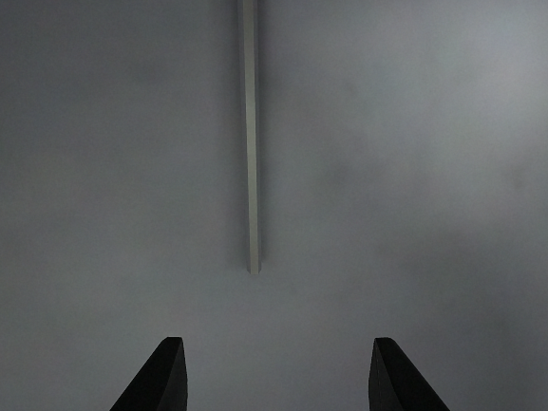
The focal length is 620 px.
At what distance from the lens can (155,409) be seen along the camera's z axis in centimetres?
8.5

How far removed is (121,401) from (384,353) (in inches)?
1.65

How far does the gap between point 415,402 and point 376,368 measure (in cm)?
1.9

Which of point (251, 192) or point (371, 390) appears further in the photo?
point (251, 192)

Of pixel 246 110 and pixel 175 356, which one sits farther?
pixel 246 110

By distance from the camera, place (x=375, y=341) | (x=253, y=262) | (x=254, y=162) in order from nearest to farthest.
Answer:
(x=375, y=341)
(x=254, y=162)
(x=253, y=262)

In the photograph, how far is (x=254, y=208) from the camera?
19.2cm

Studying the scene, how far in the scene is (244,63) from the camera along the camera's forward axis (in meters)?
0.17

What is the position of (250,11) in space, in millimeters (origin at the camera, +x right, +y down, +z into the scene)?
(-6, -49, 158)

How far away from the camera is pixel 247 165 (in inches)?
7.23

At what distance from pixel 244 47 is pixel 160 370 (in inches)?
3.77

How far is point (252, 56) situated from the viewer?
0.17 metres

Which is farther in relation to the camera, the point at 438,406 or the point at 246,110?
the point at 246,110

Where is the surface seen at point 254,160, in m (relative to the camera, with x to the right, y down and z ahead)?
(-0.006, -0.013, 0.183)

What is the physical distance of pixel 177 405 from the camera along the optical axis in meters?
0.10

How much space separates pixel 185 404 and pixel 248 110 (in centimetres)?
8.8

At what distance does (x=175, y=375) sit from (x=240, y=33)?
0.10 m

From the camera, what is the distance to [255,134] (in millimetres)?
178

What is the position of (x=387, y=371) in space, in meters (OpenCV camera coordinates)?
(0.018, 0.026, 0.096)

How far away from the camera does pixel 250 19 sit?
0.16 metres

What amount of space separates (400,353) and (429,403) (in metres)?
0.01

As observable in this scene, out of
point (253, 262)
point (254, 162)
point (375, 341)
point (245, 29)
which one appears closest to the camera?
point (375, 341)

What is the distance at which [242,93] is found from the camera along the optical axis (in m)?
0.17
